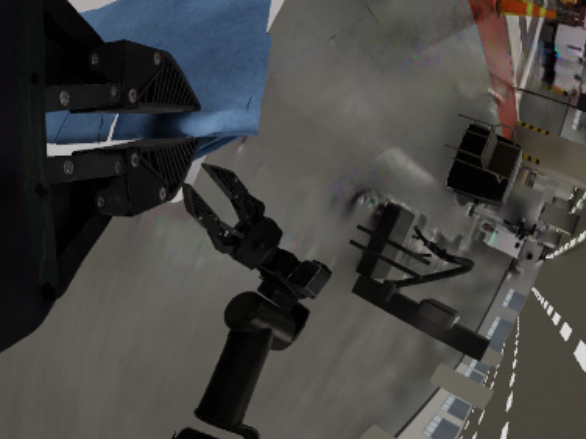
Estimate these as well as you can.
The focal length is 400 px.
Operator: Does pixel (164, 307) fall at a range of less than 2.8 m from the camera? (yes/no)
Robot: yes
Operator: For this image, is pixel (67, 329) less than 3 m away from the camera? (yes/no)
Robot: yes
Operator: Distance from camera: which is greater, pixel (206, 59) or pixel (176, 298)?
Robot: pixel (176, 298)
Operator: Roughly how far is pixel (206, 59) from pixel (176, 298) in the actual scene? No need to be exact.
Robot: 1.9 m
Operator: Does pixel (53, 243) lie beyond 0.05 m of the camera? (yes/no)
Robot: yes
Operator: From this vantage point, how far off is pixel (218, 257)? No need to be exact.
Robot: 2.1 m
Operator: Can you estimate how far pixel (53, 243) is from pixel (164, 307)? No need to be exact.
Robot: 2.0 m
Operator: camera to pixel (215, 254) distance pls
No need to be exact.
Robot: 2.0 m
